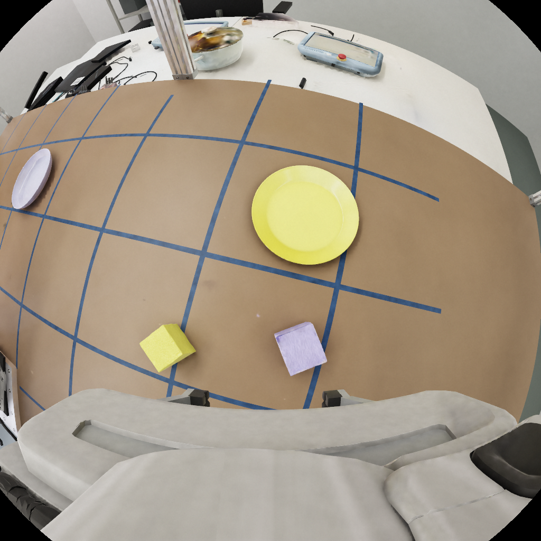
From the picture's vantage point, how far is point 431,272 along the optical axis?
398 mm

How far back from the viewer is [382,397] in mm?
360

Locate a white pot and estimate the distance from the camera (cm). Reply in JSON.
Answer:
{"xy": [217, 55], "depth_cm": 51.5}

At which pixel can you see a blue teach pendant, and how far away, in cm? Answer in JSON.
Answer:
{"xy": [308, 48], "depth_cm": 55.4}

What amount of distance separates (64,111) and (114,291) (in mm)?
771

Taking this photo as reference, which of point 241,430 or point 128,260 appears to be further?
point 128,260

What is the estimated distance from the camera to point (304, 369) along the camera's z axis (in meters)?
0.314

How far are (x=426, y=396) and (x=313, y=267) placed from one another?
0.316 meters

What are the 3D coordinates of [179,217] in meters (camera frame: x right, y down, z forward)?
(-0.169, -0.097, 0.415)

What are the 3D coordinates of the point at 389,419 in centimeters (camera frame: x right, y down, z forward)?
(5.0, 6.2, 7.9)

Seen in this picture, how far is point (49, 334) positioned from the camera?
37.3 cm

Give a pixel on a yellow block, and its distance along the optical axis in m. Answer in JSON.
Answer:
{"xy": [174, 348], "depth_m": 0.318}

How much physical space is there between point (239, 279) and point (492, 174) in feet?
2.511

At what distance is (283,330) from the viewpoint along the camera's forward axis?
373 millimetres

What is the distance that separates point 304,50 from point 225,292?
809 millimetres

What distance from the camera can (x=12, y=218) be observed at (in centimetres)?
42.5

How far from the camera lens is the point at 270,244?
1.273ft

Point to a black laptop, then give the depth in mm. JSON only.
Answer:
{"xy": [79, 80], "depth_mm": 595}

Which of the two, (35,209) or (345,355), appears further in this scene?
(35,209)

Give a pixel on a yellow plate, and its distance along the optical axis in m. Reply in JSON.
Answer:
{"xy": [303, 206], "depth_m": 0.414}

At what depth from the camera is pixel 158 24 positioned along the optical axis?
0.979 ft

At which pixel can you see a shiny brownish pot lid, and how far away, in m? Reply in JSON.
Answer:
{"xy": [211, 40], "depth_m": 0.480}

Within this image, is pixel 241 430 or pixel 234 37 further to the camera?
pixel 234 37
